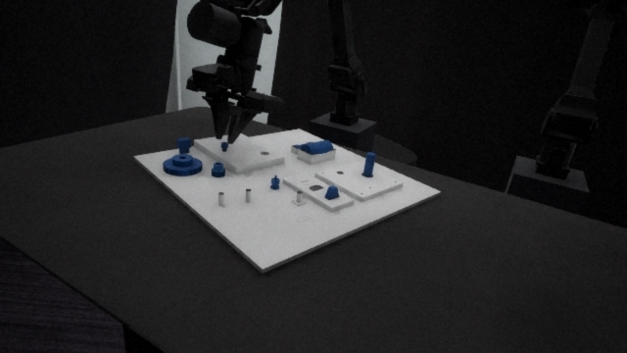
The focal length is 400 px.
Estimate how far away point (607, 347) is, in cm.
40.4
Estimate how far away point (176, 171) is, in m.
0.64
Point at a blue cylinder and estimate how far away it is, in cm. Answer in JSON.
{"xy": [367, 165], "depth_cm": 69.0}
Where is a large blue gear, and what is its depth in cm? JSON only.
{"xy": [189, 164], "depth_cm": 65.4}
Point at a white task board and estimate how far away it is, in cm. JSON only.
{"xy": [305, 213], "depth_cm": 57.3}
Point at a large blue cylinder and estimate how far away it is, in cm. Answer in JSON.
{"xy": [314, 147], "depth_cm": 74.6}
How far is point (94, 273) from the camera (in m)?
0.42
